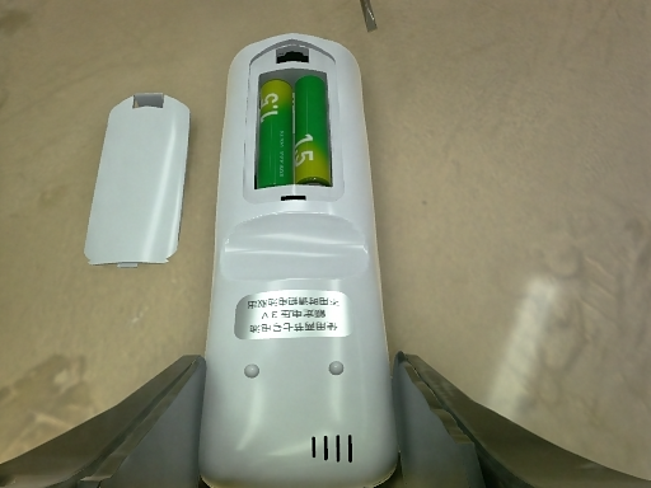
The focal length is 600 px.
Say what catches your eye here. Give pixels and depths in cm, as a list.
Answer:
- white battery cover [141,186]: 18.2 cm
- green battery [305,107]: 17.9 cm

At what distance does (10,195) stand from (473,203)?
0.144 metres

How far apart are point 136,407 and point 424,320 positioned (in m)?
0.084

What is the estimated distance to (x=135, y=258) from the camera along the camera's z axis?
0.560 ft

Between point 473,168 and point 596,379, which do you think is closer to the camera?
point 596,379

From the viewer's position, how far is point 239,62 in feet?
0.631

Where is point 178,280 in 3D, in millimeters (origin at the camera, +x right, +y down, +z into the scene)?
(-42, 10, 168)

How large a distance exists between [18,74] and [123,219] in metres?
0.086

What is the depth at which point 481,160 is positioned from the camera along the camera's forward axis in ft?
0.633

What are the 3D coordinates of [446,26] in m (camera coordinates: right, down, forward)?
(0.047, -0.085, 0.231)

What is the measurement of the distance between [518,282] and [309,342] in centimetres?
6.8

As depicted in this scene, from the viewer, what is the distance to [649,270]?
0.170 m

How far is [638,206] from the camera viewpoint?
18.2 cm

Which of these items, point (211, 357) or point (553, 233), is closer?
point (211, 357)

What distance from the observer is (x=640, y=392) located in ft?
0.492

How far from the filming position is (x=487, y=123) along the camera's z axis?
0.663 ft

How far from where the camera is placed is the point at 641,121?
0.202 meters
